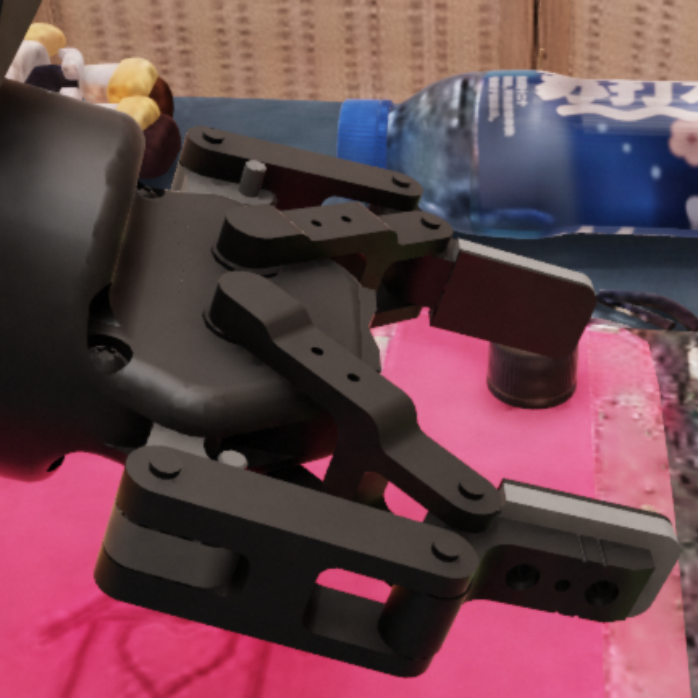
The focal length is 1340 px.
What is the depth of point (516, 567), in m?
0.25
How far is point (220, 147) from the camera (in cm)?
31.3
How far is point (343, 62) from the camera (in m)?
1.18
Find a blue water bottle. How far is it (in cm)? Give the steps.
Pixel: (474, 123)
Endpoints: (614, 234), (619, 79)
Apparent size = sqrt((619 - 614)^2 + (234 - 79)^2) = 155 px
Actual size ≈ 6.3 cm
Depth = focal length * actual size / apparent size = 1340 * 6.3 / 155 = 54.5 cm
